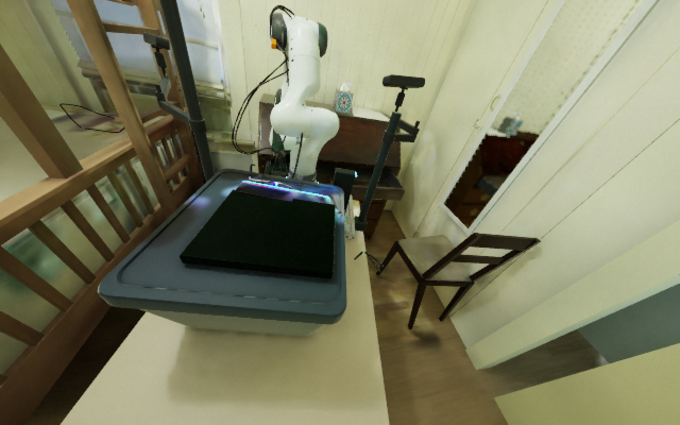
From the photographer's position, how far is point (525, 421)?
3.284ft

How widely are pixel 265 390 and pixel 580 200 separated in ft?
4.33

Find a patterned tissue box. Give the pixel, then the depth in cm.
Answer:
(339, 105), 141.9 cm

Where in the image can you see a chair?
(426, 264)

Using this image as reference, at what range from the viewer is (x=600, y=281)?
76.2cm

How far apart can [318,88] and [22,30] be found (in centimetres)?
178.6

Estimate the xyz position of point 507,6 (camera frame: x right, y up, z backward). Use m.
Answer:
(0.985, 1.210, -1.166)

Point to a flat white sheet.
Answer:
[373, 114]

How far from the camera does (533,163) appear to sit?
39.61 inches

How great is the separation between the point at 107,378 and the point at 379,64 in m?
1.98

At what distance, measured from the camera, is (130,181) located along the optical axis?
90.7 cm

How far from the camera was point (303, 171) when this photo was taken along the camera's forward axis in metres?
0.81

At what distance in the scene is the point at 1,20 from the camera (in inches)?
41.40

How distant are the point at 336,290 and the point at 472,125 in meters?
1.55

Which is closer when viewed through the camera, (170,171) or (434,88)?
(170,171)

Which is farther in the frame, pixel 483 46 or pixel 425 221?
pixel 425 221

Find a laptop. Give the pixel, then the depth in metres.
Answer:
[255,238], 0.406 metres

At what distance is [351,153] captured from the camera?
138.1 cm

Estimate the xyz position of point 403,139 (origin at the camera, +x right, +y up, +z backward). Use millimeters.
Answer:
(216, 249, -677)

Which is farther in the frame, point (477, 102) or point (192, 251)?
point (477, 102)

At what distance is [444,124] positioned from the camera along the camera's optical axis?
163.0 cm
